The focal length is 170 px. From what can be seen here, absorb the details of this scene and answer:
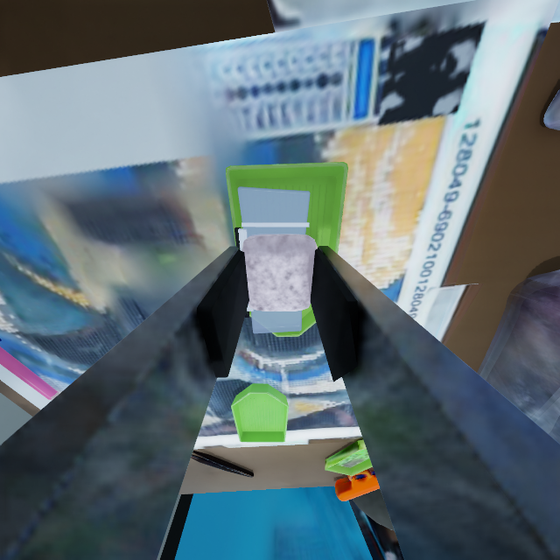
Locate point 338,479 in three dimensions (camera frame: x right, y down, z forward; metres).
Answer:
(0.090, 0.310, 0.258)

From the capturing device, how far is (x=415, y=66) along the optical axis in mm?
59

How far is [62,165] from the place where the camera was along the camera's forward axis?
0.237 feet

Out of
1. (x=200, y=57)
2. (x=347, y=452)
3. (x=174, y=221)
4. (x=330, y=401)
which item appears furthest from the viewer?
(x=347, y=452)

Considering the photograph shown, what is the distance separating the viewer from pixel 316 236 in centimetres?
8.4

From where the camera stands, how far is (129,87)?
61mm

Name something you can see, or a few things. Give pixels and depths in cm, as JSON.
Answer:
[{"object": "empty green tray", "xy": [253, 403], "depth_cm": 15.5}, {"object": "black tweezers", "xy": [219, 464], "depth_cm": 21.5}]

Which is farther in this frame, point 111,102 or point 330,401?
point 330,401

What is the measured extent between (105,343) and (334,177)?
0.18 meters

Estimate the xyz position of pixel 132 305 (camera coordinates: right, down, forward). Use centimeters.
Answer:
(-9.4, 1.6, 10.6)

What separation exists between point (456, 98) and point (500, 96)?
17 millimetres

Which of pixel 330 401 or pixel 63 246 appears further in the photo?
pixel 330 401

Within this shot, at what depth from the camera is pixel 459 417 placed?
0.02m

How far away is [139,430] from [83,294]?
0.13 meters

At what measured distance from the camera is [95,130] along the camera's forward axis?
0.220 ft

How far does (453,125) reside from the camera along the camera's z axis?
0.218ft

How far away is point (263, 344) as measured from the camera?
4.83 inches

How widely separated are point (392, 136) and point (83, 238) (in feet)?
0.51
